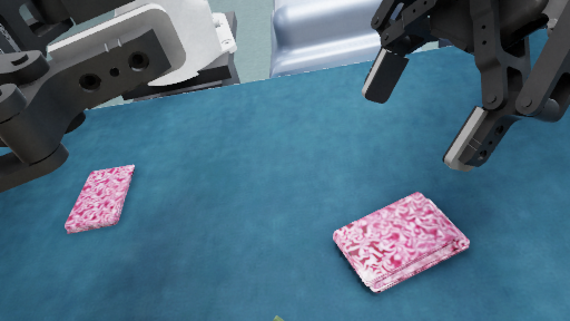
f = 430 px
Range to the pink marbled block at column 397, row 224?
0.358m
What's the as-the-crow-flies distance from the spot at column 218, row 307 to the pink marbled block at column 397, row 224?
0.163m
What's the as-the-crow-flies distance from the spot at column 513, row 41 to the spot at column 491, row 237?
0.170m
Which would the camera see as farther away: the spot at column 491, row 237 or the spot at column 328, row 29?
the spot at column 328, row 29
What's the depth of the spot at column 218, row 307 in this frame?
0.347m
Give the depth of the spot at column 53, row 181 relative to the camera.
0.527m
